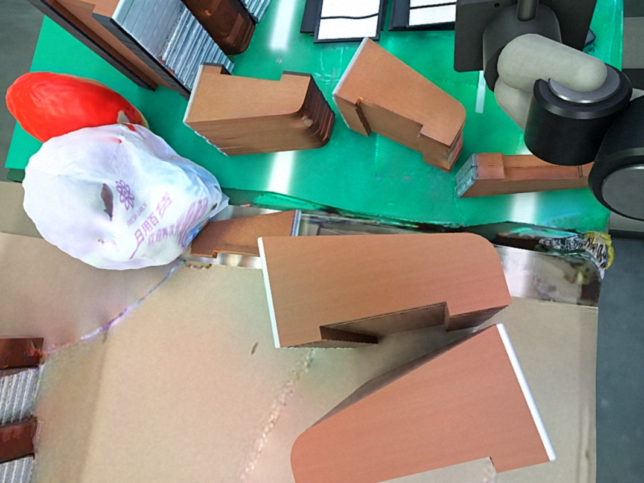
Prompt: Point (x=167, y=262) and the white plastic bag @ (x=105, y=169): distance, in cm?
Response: roughly 15.3 centimetres

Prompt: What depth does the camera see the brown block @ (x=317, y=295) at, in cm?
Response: roughly 32.0 centimetres

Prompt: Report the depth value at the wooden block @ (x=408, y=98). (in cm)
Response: roughly 54.0 centimetres

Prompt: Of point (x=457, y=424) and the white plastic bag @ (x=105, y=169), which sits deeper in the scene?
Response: the white plastic bag @ (x=105, y=169)

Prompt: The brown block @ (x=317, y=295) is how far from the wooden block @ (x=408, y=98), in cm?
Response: roughly 31.3 centimetres

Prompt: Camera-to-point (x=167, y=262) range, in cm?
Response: roughly 65.4 centimetres

